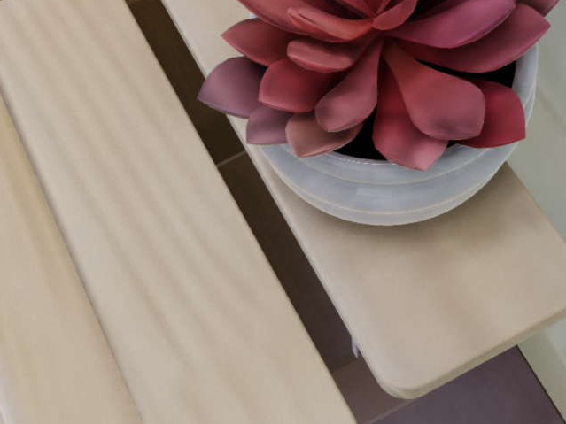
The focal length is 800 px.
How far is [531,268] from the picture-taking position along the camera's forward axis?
186 mm

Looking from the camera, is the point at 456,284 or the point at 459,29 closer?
the point at 459,29

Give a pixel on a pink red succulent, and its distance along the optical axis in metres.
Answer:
(400, 124), 0.152 metres

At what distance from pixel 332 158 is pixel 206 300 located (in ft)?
0.31

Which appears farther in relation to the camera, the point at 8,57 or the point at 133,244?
the point at 8,57

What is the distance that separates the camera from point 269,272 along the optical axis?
0.24 meters

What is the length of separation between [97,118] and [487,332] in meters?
0.15

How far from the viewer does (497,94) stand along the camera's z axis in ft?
0.50

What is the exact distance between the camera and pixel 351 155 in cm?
16.3

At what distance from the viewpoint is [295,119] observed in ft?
0.49

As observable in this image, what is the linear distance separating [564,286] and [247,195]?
0.801ft

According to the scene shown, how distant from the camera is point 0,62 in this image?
0.28 meters

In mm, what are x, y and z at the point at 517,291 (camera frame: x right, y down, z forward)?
(53, 18, 184)

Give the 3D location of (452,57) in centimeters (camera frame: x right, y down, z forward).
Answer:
(3.2, -2.9, 15.4)

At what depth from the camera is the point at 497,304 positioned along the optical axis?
183 mm

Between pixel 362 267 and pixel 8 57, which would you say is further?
pixel 8 57

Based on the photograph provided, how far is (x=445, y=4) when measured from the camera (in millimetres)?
157
